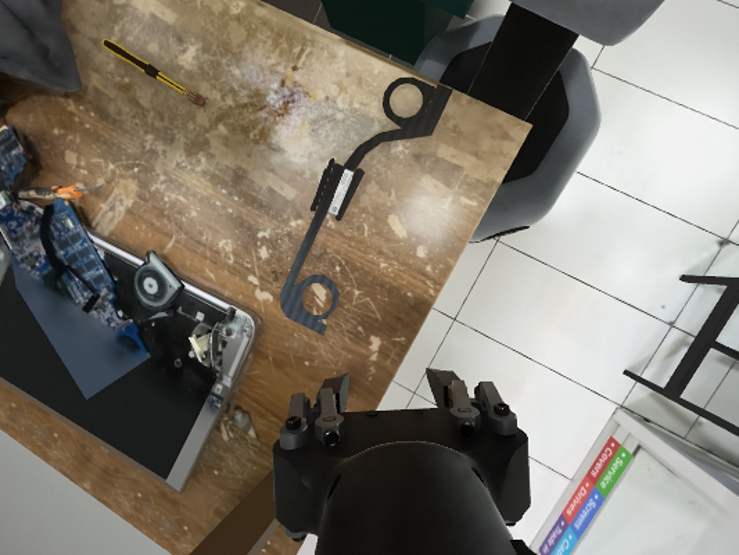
- Are the camera and the blue laptop motherboard at (57, 275) less than 16 cm apart? Return a boolean.
- False
- Are the camera and the black laptop chassis at (182, 389) less than 20 cm apart? Return a boolean.
- False
- Are the camera and the spot at pixel (444, 405) less than 20 cm apart? Return a boolean.
- True
- Are the camera and the laptop blower fan at (153, 275) less than 14 cm apart? Return a boolean.
- False
- Are the camera and the spot at pixel (524, 480) less than 20 cm apart? Return a boolean.
- True
